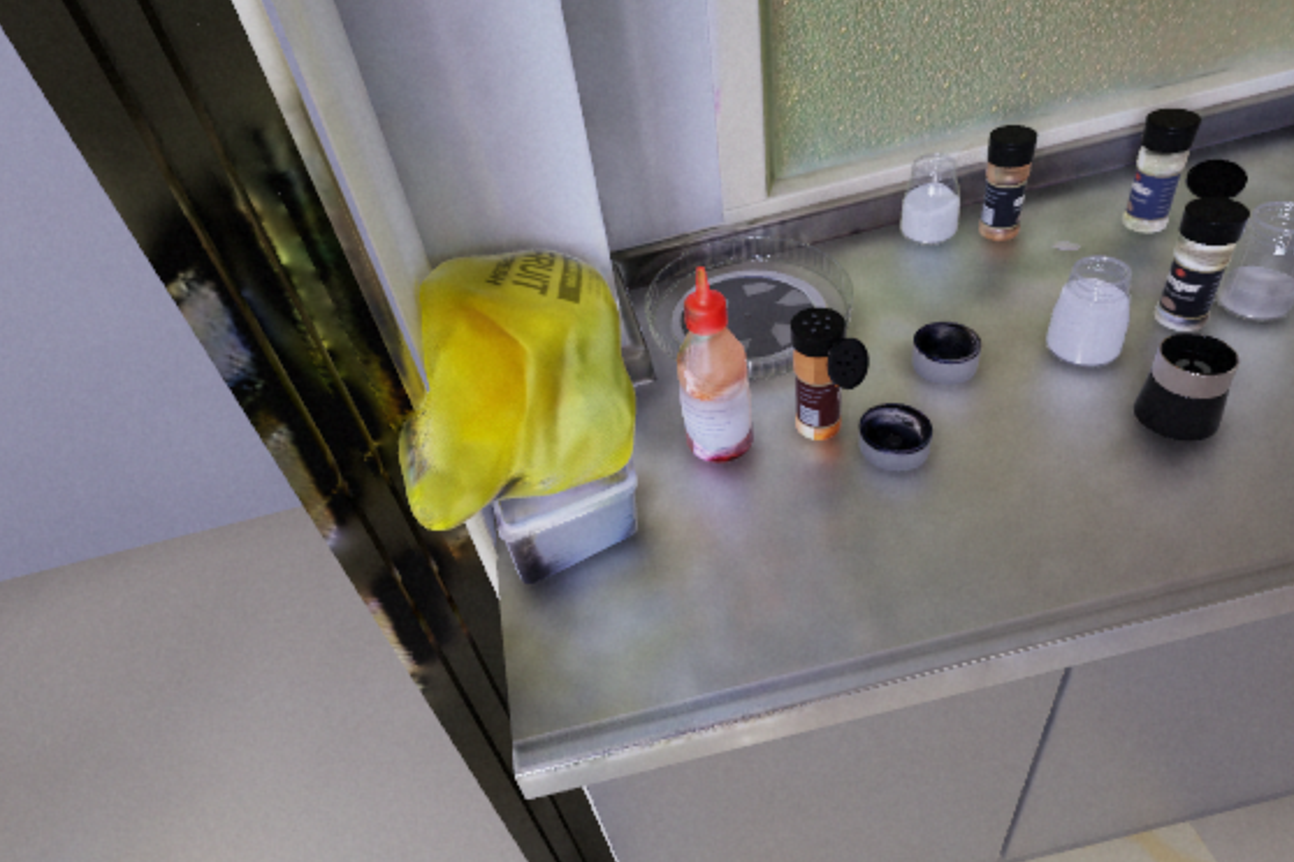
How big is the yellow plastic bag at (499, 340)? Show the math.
Actual size ≈ 19.0 cm
Edge pixels: (482, 255), (530, 495)
Size in the image = sqrt((530 - 482)^2 + (495 - 255)^2) = 245 px
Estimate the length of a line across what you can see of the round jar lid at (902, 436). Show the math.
Actual size ≈ 5.6 cm
Edge pixels: (858, 436), (932, 436)
Size in the image = 932 - 858 = 74 px
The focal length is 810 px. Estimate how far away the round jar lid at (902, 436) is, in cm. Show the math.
Depth = focal length * actual size / size in the image = 810 * 5.6 / 74 = 61.3 cm
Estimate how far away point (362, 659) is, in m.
1.46
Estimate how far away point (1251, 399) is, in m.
0.62
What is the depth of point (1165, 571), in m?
0.53
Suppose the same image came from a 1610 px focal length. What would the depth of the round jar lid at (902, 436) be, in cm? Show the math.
Depth = focal length * actual size / size in the image = 1610 * 5.6 / 74 = 121.8 cm
